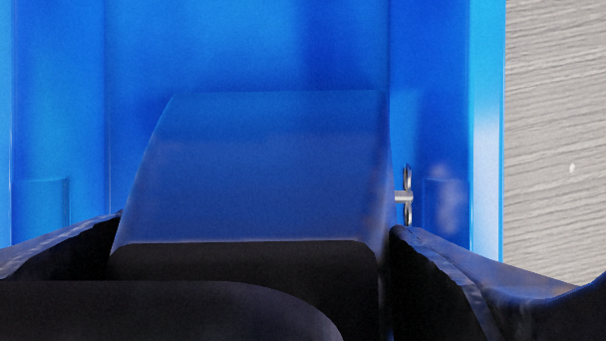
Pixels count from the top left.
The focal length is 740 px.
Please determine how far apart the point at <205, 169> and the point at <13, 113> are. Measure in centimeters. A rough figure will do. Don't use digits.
Nine centimetres
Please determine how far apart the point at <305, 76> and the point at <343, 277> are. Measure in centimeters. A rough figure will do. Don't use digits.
Twenty-three centimetres
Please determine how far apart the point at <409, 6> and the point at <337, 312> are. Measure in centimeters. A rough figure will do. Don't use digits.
Twenty-one centimetres
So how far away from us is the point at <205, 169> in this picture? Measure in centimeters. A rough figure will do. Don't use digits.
Fifteen centimetres
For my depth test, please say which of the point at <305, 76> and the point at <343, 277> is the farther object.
The point at <305, 76>
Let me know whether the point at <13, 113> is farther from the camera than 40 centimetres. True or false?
False
